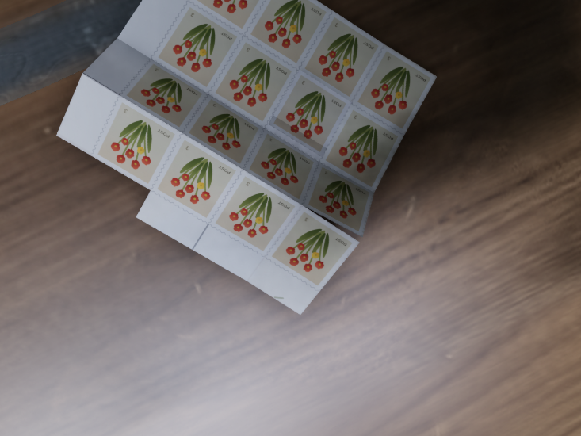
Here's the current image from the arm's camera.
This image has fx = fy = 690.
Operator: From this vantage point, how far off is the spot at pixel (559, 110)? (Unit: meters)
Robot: 0.265 meters
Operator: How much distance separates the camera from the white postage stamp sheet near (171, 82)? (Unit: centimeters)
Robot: 22.9 centimeters
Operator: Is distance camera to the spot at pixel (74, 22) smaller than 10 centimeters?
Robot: No
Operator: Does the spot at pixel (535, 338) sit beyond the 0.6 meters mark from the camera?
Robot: No
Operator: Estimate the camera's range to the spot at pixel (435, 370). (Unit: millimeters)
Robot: 256 millimeters
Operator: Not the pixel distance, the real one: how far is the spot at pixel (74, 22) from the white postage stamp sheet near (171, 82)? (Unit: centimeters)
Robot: 4.1 centimeters
